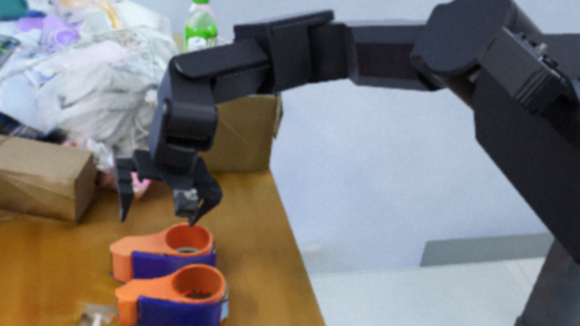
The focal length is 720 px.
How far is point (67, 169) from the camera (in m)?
1.147
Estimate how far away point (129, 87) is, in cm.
124.9
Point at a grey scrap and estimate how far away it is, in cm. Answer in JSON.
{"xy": [95, 315], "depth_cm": 103.6}
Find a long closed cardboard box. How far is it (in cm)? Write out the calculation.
Location: (11, 180)
Opposite edges: (8, 210), (22, 138)
Apparent size = sqrt((22 - 8)**2 + (210 - 138)**2) = 73 px
Actual size ~ 12.0 cm
Depth = focal length * actual size / apparent size = 720 * 12.0 / 73 = 118.4 cm
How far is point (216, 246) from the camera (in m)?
1.185
